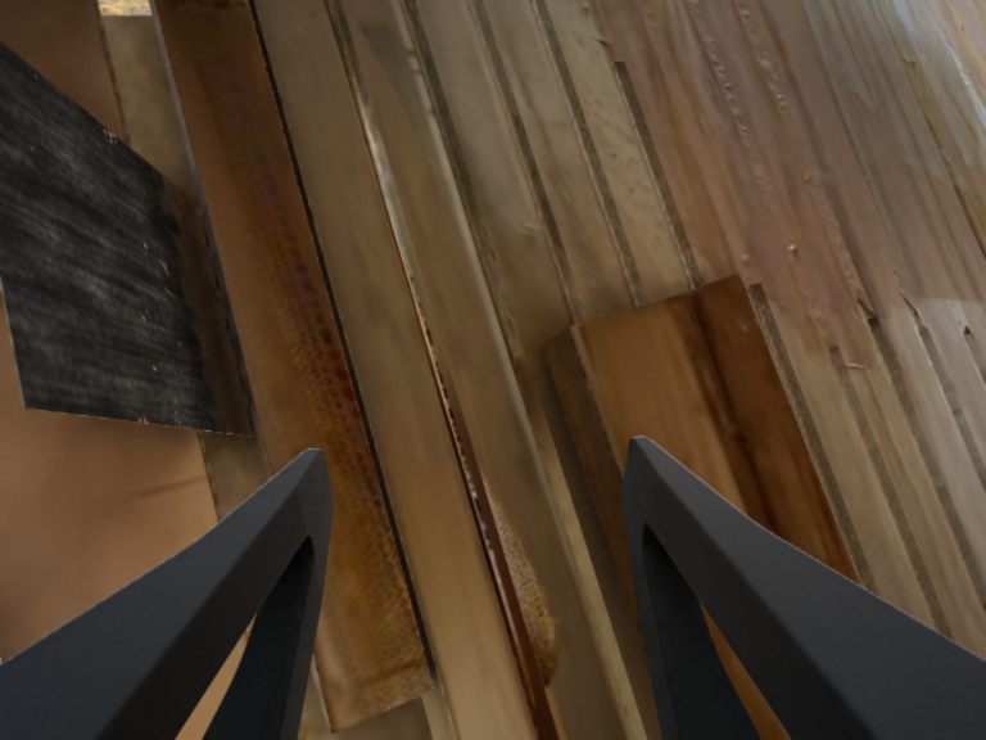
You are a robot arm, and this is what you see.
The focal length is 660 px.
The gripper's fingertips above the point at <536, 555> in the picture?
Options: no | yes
yes
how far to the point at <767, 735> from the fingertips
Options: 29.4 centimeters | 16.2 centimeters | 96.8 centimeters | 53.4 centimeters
16.2 centimeters
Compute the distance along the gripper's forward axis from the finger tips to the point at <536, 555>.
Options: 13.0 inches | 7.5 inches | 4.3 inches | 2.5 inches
2.5 inches
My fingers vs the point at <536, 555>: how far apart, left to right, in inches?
Right: 0.7 inches.
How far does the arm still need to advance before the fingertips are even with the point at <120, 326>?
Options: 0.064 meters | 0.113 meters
0.064 meters
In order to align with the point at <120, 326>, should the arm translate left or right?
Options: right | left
left
